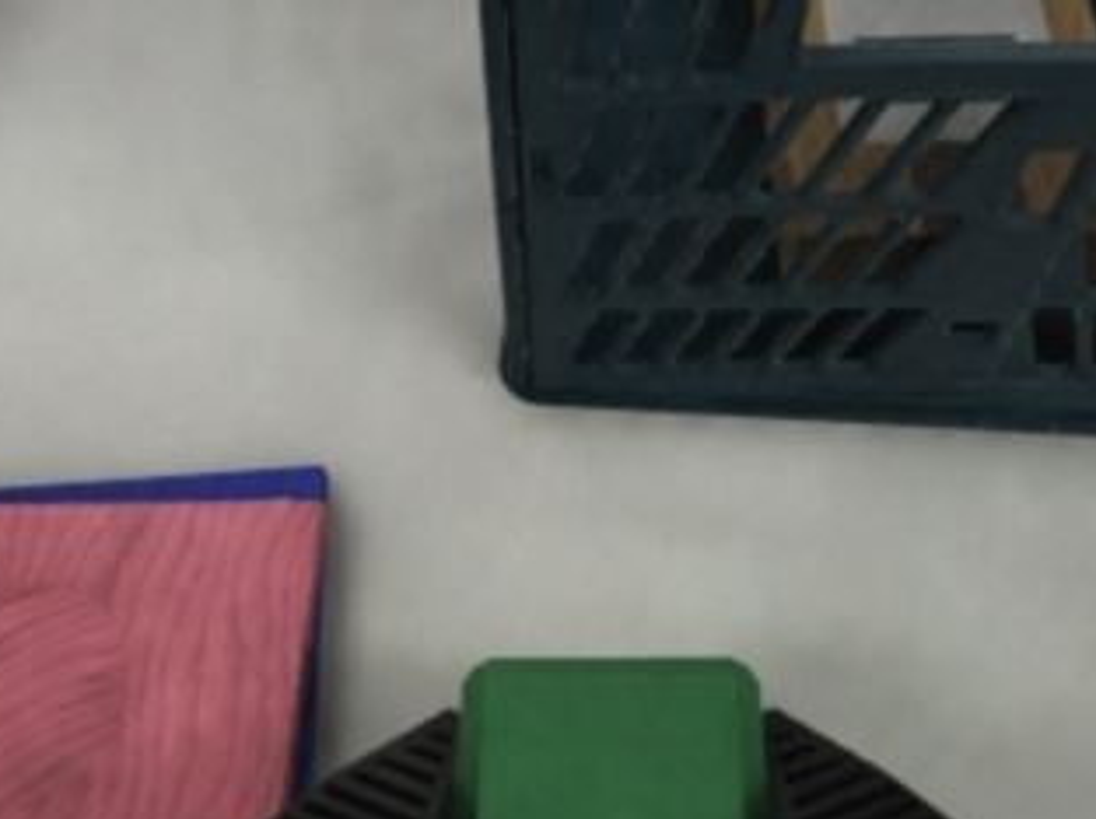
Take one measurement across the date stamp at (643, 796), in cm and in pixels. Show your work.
Physical size ≈ 4.3 cm
Opposite edges: (456, 796), (766, 796)
Apparent size = 766 - 456 = 310 px
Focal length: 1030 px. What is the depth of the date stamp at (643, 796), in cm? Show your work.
Distance = focal length · physical size / apparent size = 1030 · 4.3 / 310 = 14.3 cm
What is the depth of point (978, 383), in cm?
24.2
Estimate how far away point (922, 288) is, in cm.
21.5
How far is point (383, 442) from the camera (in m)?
0.252
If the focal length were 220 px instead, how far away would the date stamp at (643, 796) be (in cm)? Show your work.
Distance = focal length · physical size / apparent size = 220 · 4.3 / 310 = 3.1 cm
